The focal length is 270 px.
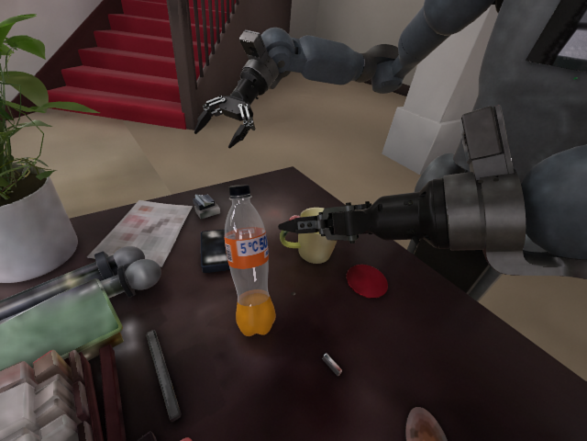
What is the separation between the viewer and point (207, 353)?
0.43 m

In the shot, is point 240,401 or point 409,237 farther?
point 240,401

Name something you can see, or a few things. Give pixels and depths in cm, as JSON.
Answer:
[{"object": "clear bottle", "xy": [252, 285], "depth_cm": 41.4}, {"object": "dark red bar", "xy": [109, 378], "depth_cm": 37.3}, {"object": "potted plant", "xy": [31, 243], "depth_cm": 46.8}, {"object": "grey bar", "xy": [168, 390], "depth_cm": 37.8}]

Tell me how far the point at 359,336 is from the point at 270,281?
0.20 metres

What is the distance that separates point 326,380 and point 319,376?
11 millimetres

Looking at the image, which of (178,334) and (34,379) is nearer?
(34,379)

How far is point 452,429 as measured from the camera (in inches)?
15.25

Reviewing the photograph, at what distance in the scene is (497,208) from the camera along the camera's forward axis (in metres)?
0.22

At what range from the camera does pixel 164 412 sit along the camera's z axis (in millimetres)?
368

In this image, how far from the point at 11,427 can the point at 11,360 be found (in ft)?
0.40

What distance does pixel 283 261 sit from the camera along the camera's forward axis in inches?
23.78

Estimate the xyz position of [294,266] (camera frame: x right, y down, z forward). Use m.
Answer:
(0.003, 0.101, 0.595)

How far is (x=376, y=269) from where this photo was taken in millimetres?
608

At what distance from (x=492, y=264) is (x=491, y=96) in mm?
346

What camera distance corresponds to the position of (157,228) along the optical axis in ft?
2.10

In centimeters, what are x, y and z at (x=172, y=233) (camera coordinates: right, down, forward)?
(-27.8, 3.1, 62.9)

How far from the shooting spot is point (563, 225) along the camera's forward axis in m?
0.20

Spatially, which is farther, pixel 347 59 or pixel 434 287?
pixel 347 59
